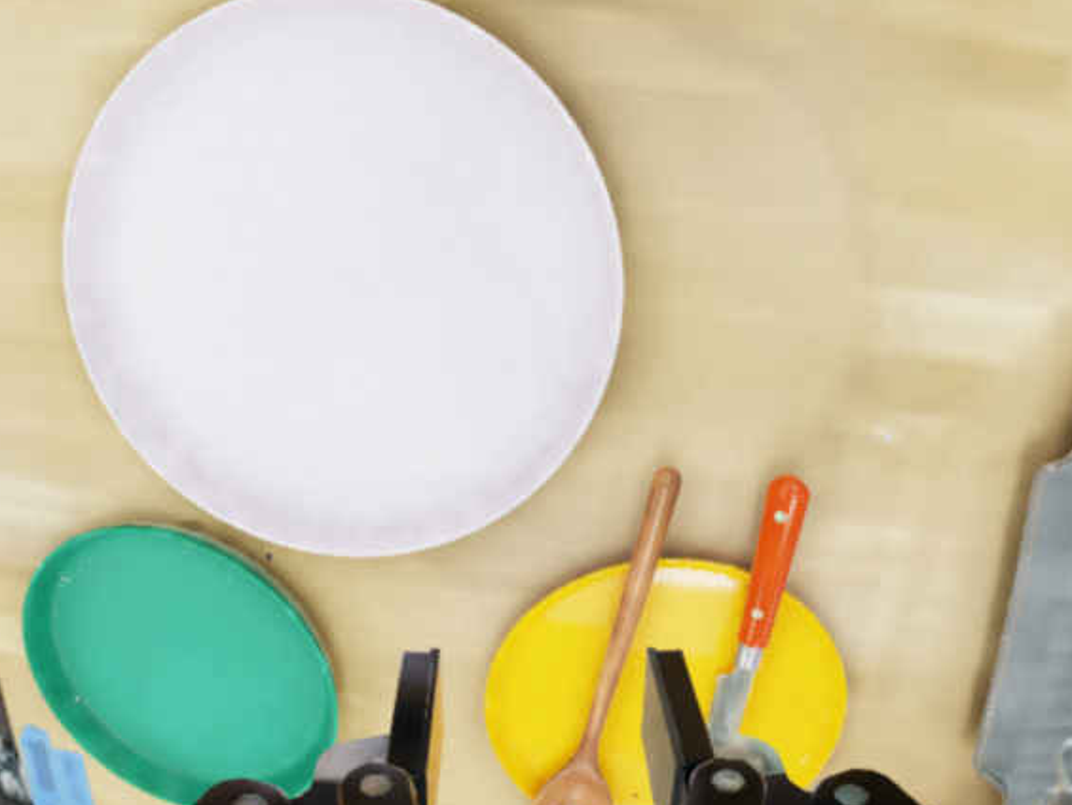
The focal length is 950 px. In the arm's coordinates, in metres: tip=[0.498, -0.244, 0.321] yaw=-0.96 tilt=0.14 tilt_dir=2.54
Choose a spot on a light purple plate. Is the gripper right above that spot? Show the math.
Light purple plate: at (253, 308)
Spot straight below the gripper: (590, 356)
Offset right in the picture: about -0.146 m
Offset up in the picture: about 0.016 m
Picture right, in the arm's axes = (cos(yaw), sin(yaw)) = (cos(-0.96), sin(-0.96)) = (0.574, -0.819)
Picture up, in the arm's axes = (-sin(yaw), cos(yaw)) = (0.819, 0.574)
Move = offset right * picture right + offset up * picture up = -0.146 * (0.574, -0.819) + 0.016 * (0.819, 0.574) = (-0.071, 0.129) m
New position = tip + move = (0.498, -0.244) + (-0.071, 0.129) = (0.427, -0.115) m
Distance to move = sqrt((-0.071)^2 + 0.129^2) = 0.147 m
Lined up (within 0.02 m)? 0.147 >= 0.02, so no
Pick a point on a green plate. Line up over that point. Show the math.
Green plate: at (171, 640)
Spot straight below the gripper: (590, 356)
Offset right in the picture: about -0.214 m
Offset up in the picture: about -0.165 m
Picture right, in the arm's axes = (cos(yaw), sin(yaw)) = (cos(-0.96), sin(-0.96)) = (0.574, -0.819)
Picture up, in the arm's axes = (-sin(yaw), cos(yaw)) = (0.819, 0.574)
Move = offset right * picture right + offset up * picture up = -0.214 * (0.574, -0.819) + (-0.165) * (0.819, 0.574) = (-0.258, 0.081) m
New position = tip + move = (0.498, -0.244) + (-0.258, 0.081) = (0.240, -0.163) m
Distance to move = sqrt((-0.258)^2 + 0.081^2) = 0.270 m
Lined up already (within 0.02 m)? 0.270 >= 0.02, so no
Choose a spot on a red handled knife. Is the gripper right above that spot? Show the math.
Red handled knife: at (754, 625)
Spot straight below the gripper: (590, 356)
Offset right in the picture: about 0.079 m
Offset up in the picture: about -0.116 m
Picture right, in the arm's axes = (cos(yaw), sin(yaw)) = (cos(-0.96), sin(-0.96)) = (0.574, -0.819)
Picture up, in the arm's axes = (-sin(yaw), cos(yaw)) = (0.819, 0.574)
Move = offset right * picture right + offset up * picture up = 0.079 * (0.574, -0.819) + (-0.116) * (0.819, 0.574) = (-0.050, -0.131) m
New position = tip + move = (0.498, -0.244) + (-0.050, -0.131) = (0.448, -0.375) m
Distance to move = sqrt((-0.050)^2 + (-0.131)^2) = 0.140 m
Lined up (within 0.02 m)? 0.140 >= 0.02, so no
